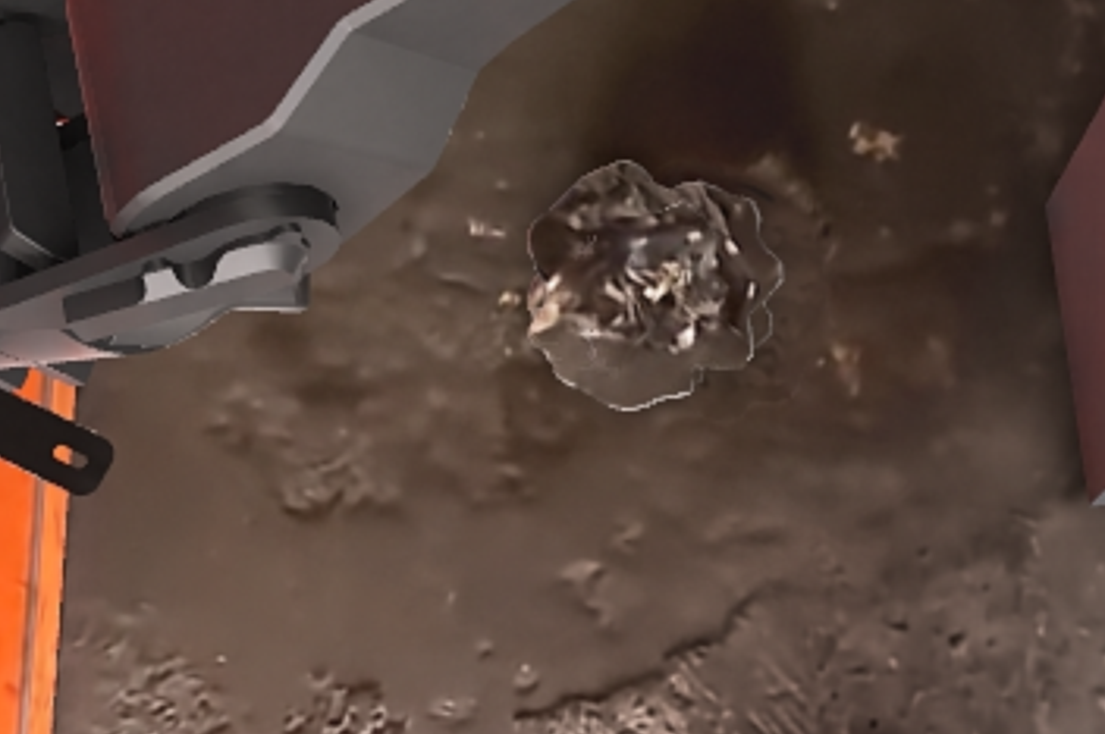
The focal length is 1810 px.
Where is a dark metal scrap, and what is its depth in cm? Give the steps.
Pixel: (641, 249)
Endpoints: (531, 285), (777, 285)
Span in the image = 777 - 531 = 246 px
Physical span ≈ 11.1 cm
Depth = focal length · physical span / span in the image = 1810 · 11.1 / 246 = 81.7 cm
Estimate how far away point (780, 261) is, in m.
0.819
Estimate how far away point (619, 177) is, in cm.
82.1
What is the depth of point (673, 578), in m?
0.789
